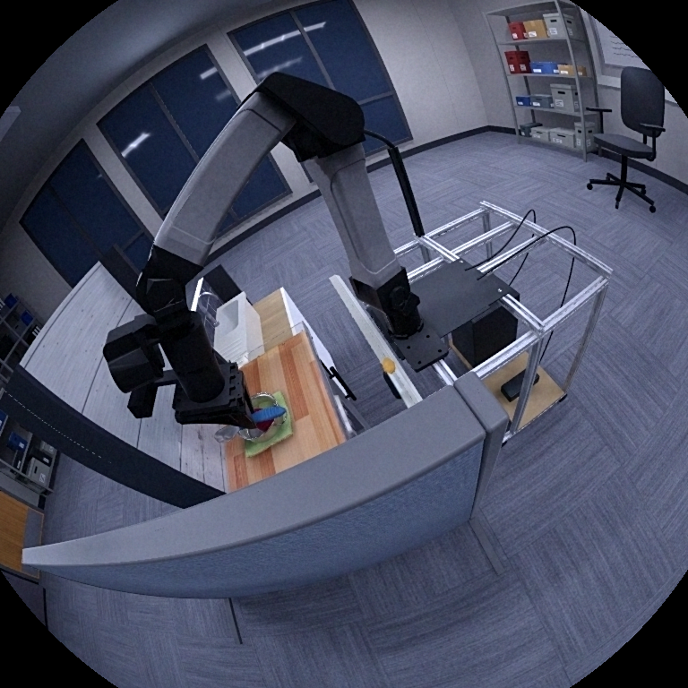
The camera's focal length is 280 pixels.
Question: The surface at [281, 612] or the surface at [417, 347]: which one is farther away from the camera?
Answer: the surface at [281, 612]

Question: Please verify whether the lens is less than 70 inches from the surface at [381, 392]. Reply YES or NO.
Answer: YES

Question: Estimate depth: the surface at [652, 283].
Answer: 32.6 inches

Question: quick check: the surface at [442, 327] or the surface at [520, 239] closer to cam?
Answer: the surface at [442, 327]

